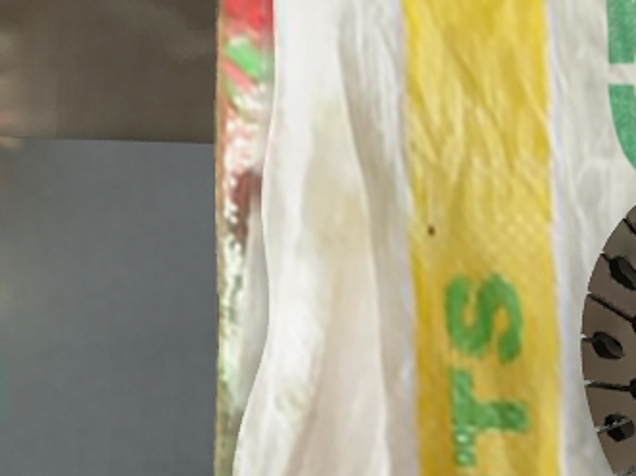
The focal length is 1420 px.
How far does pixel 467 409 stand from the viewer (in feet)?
1.382

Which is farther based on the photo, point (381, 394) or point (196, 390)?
point (196, 390)

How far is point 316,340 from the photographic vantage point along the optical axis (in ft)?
1.383

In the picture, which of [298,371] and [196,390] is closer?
[298,371]

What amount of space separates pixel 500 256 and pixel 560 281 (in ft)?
0.062

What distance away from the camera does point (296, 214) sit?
0.427m

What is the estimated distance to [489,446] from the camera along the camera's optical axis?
42.0 centimetres

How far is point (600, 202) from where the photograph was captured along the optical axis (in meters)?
0.433

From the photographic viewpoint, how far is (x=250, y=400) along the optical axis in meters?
0.418

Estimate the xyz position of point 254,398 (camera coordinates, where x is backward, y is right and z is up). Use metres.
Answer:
(-0.418, -0.019, -0.047)

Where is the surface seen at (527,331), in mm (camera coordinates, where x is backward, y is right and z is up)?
(-426, 62, -27)

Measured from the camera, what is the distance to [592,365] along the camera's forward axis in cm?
41.1

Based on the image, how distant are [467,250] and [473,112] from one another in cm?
4.2

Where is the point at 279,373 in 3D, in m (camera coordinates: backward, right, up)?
(-0.419, -0.011, -0.040)

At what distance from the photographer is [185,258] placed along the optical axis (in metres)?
0.740

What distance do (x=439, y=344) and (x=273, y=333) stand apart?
0.049m

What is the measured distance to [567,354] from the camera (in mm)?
426

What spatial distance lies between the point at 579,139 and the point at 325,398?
0.360ft

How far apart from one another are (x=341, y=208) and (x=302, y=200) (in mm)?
12

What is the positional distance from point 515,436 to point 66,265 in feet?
1.208
